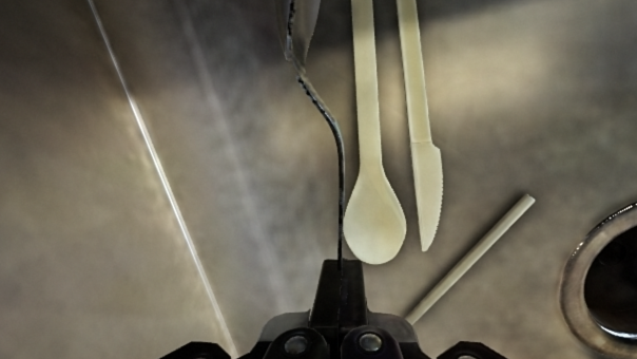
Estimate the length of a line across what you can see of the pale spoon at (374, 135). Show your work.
Physical size ~ 13.0 cm
Edge pixels: (374, 25), (374, 263)
Apparent size = 263 - 25 = 238 px
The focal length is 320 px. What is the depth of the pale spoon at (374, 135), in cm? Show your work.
Distance from the camera = focal length * physical size / apparent size = 320 * 13.0 / 238 = 17.5 cm
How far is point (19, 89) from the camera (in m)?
0.122
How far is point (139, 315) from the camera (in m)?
0.155
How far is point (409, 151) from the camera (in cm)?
18.3
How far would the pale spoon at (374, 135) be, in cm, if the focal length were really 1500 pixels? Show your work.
Distance from the camera = focal length * physical size / apparent size = 1500 * 13.0 / 238 = 81.9 cm
